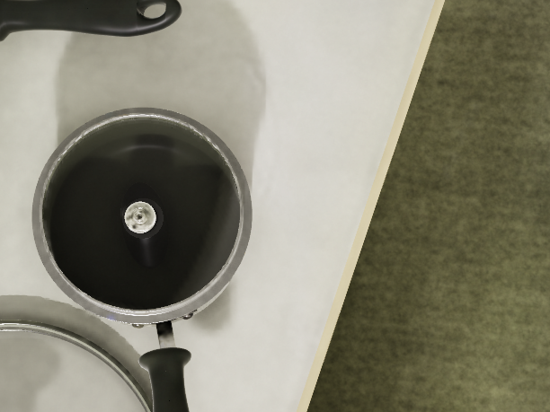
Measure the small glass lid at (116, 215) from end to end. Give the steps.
Real span: about 15.3 cm
Opposite edges: (31, 215), (252, 215)
Apparent span = 252 - 31 = 221 px
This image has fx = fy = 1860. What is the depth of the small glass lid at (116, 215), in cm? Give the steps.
Depth = focal length * real span / apparent span = 1860 * 15.3 / 221 = 128.8 cm
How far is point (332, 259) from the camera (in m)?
1.347
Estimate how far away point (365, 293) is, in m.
1.791
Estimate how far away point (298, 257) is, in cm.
134.8
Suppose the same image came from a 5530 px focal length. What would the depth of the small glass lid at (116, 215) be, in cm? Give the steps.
Depth = focal length * real span / apparent span = 5530 * 15.3 / 221 = 382.8 cm
